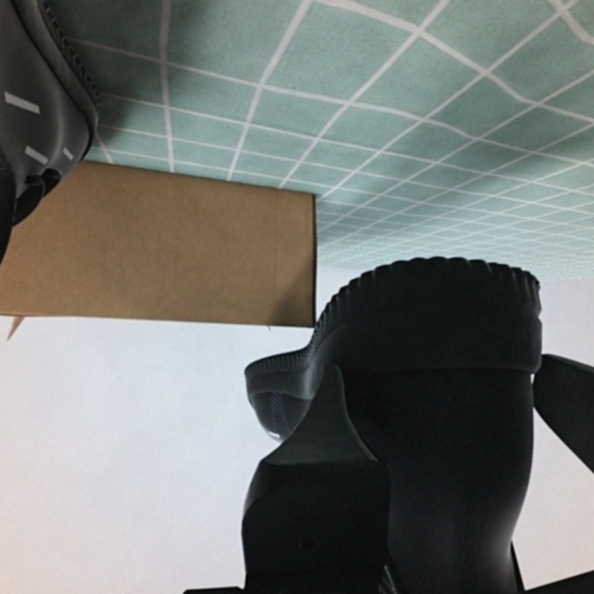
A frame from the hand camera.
### Given 7.3 cm, is the spot at (500, 90) nearer the camera than that? True or false?
False.

### Given 7.4 cm, is the spot at (337, 326) nearer the camera than that? True or false?
False.

### Given 10 cm, is the spot at (279, 391) nearer the camera than that? True or false?
False.

### Given 13 cm, is the spot at (357, 94) nearer the camera than that? True or false?
False.

### Given 10 cm, is the spot at (407, 45) nearer the camera than that? True or false?
False.

### Given 80 cm, is the spot at (580, 240) nearer the camera than that? True or false?
True.

### Kindly provide the distance between the spot at (357, 94) and the spot at (337, 326).
13.2 cm.

